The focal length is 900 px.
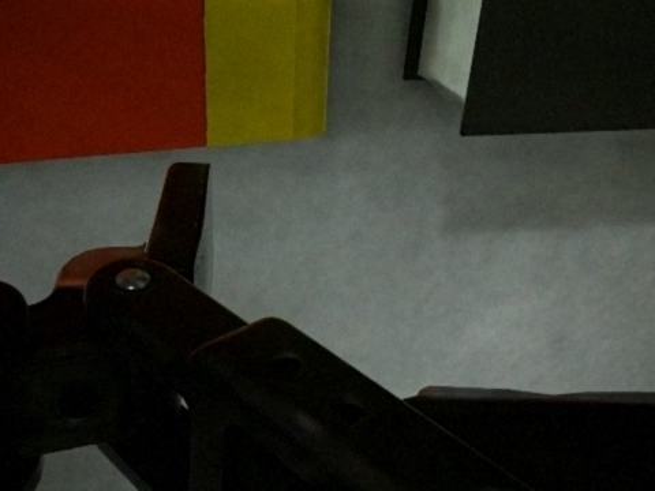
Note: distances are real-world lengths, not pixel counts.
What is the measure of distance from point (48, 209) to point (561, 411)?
0.685 ft

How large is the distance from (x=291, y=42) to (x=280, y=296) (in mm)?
112

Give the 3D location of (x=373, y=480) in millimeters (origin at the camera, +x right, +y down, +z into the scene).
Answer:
(4, 21, 79)

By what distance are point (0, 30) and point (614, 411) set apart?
0.163m

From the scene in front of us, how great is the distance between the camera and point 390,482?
0.259 ft

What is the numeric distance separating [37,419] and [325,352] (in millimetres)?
41

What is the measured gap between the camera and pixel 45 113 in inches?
8.52

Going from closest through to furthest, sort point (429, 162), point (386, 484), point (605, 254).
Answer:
point (386, 484), point (429, 162), point (605, 254)

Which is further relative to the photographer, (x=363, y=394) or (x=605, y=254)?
(x=605, y=254)

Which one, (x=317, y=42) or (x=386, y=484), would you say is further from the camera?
(x=317, y=42)

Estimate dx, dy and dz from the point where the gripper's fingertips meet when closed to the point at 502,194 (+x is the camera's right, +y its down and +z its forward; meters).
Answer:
(0.040, -0.007, 0.148)

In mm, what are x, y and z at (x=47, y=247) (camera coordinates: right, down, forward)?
(-87, 1, 279)

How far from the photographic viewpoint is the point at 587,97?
0.842 ft

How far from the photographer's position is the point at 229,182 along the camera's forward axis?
28.7cm

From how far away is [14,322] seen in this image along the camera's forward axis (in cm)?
10.5

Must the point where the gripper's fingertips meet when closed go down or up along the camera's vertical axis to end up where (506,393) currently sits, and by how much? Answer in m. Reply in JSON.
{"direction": "down", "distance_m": 0.028}

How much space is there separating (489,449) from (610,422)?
15 millimetres

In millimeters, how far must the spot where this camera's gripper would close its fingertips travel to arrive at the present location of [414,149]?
130

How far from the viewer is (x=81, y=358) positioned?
109 millimetres

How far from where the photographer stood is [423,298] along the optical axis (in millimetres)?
333

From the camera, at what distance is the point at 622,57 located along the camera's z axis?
0.832 ft

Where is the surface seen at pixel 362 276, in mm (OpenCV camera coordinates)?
(12, 11, 320)

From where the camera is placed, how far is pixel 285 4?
0.725 ft

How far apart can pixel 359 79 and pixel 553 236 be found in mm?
104

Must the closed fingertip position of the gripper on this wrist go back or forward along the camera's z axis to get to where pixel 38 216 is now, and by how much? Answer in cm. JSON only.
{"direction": "forward", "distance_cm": 10.1}

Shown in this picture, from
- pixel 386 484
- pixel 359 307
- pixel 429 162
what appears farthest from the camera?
pixel 359 307

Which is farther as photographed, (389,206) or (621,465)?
(389,206)
